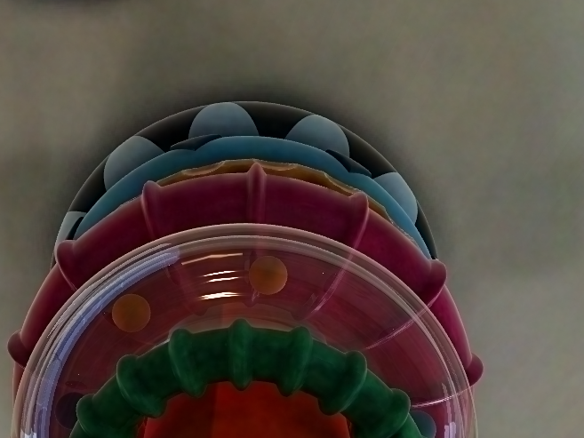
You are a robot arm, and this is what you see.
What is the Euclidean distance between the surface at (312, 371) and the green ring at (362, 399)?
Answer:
roughly 0.9 cm
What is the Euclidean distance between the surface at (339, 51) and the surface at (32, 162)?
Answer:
roughly 8.9 cm
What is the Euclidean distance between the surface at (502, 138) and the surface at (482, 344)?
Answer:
roughly 6.0 cm
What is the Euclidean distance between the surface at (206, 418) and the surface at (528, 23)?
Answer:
roughly 16.4 cm
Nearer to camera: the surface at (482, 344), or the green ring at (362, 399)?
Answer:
the green ring at (362, 399)
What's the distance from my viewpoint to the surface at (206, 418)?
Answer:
roughly 16.1 cm
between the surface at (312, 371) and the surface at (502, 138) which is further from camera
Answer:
the surface at (502, 138)
